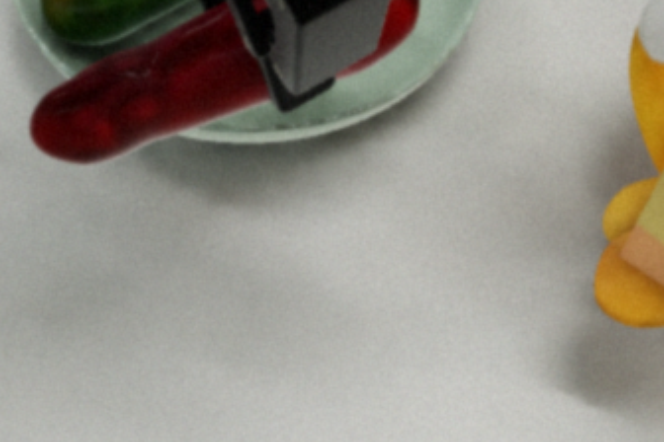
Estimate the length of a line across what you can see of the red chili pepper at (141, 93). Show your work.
Physical size ~ 3.0 cm
Edges: (121, 51), (162, 138)
Size in the image = sqrt((162 - 121)**2 + (138 - 51)**2) = 96 px
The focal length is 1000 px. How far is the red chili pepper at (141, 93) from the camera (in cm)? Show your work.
Depth = focal length * physical size / size in the image = 1000 * 3.0 / 96 = 31.2 cm
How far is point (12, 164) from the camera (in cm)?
38.6
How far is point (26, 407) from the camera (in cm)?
32.9
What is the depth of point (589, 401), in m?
0.337
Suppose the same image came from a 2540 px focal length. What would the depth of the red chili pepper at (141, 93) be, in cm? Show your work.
Depth = focal length * physical size / size in the image = 2540 * 3.0 / 96 = 79.4 cm
